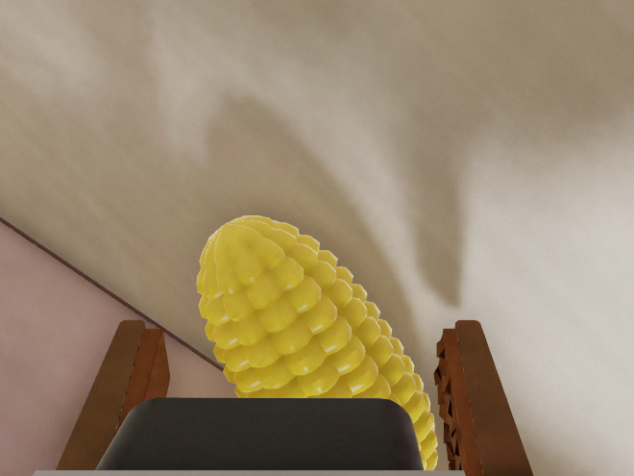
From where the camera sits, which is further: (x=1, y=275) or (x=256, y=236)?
(x=1, y=275)

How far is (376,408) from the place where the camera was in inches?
2.53

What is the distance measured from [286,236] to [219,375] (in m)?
0.049

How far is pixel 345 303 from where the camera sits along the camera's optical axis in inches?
5.35

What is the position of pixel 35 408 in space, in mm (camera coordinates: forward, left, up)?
(143, 49, -30)

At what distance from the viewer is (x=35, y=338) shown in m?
0.153

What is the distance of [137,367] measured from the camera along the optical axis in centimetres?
13.0

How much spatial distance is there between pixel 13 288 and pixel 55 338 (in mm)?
13

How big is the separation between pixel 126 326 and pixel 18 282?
0.036 m

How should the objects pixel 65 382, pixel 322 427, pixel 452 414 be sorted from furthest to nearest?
pixel 65 382, pixel 452 414, pixel 322 427

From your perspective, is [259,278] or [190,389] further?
[190,389]

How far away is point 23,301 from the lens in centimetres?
15.8

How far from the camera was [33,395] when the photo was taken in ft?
0.473

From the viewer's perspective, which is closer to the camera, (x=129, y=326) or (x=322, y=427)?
(x=322, y=427)

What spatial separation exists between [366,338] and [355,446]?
80mm

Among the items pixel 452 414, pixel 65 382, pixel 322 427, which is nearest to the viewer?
pixel 322 427

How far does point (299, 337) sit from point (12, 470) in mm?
52

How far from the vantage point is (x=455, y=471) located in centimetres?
5.1

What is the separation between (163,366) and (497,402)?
0.056 metres

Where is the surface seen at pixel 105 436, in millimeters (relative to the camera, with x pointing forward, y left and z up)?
(118, 31, -29)

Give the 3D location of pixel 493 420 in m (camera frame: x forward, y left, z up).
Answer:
(0.120, -0.026, -0.027)

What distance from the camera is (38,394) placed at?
0.145 meters

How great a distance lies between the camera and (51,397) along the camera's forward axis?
146 mm
